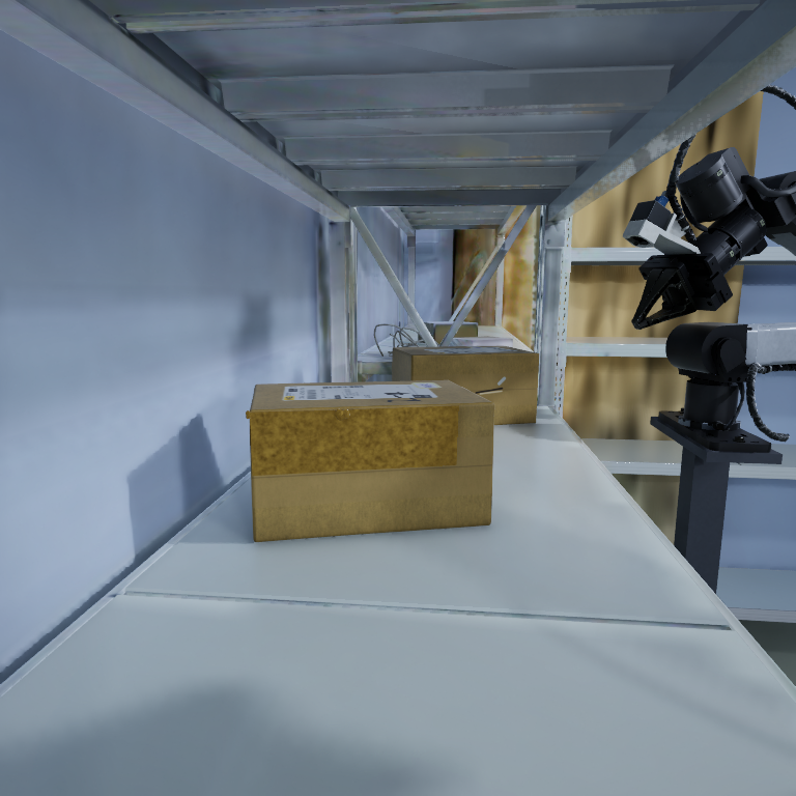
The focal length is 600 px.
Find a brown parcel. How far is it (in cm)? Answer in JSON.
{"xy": [439, 435], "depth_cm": 47.1}
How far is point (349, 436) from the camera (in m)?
0.456
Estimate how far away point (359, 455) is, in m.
0.461
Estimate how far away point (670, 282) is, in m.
0.727
